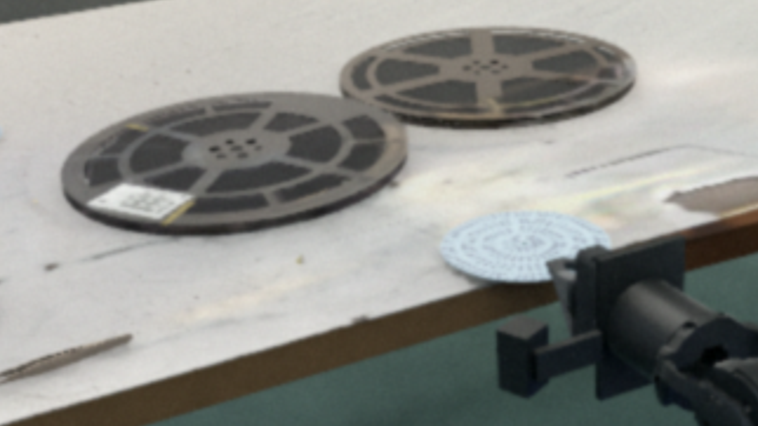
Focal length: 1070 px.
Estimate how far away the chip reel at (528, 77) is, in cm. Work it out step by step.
Actual size: about 32.1 cm
Edge pixels: (338, 77), (635, 77)
Size in the image = 635 - 338 = 297 px
Distance = focal length * actual size / size in the image = 1070 * 32.1 / 297 = 115.6 cm
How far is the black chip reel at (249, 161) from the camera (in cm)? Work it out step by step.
Actual size: about 31.9 cm
Edge pixels: (61, 185), (409, 142)
Size in the image = sqrt((409 - 61)^2 + (185 - 142)^2) = 351 px
Distance = focal length * actual size / size in the image = 1070 * 31.9 / 351 = 97.2 cm
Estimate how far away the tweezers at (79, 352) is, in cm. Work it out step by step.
Actual size: about 8.8 cm
Edge pixels: (0, 379), (131, 335)
Size in the image = sqrt((131 - 0)^2 + (379 - 335)^2) = 138 px
Distance = focal length * actual size / size in the image = 1070 * 8.8 / 138 = 68.2 cm
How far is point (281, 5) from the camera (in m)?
1.559
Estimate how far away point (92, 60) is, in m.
1.367
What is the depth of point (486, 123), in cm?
106.5
